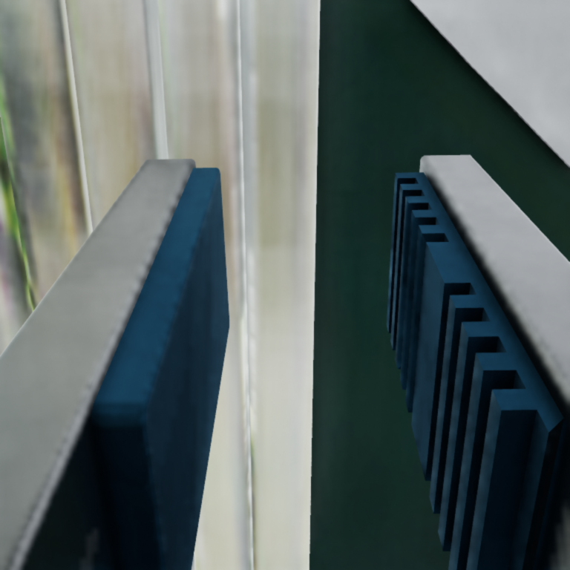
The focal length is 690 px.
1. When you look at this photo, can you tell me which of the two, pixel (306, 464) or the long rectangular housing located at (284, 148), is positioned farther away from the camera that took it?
pixel (306, 464)
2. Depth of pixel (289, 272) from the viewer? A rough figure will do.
approximately 11 cm
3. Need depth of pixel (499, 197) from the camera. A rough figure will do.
approximately 7 cm
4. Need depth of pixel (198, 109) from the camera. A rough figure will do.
approximately 10 cm
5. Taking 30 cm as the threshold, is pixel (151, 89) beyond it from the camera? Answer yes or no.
no
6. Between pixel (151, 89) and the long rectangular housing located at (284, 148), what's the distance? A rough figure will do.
approximately 2 cm
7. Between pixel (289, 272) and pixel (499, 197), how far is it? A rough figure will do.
approximately 5 cm
